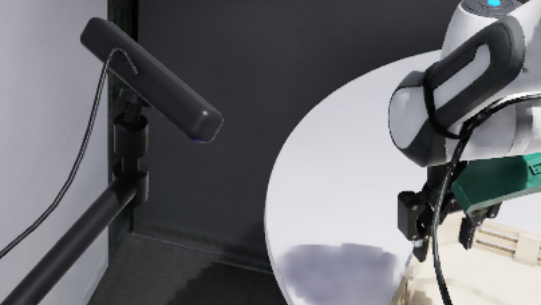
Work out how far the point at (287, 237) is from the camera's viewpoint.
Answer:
around 2.00 meters
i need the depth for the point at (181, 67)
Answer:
around 2.84 meters
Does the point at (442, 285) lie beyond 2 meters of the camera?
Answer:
no
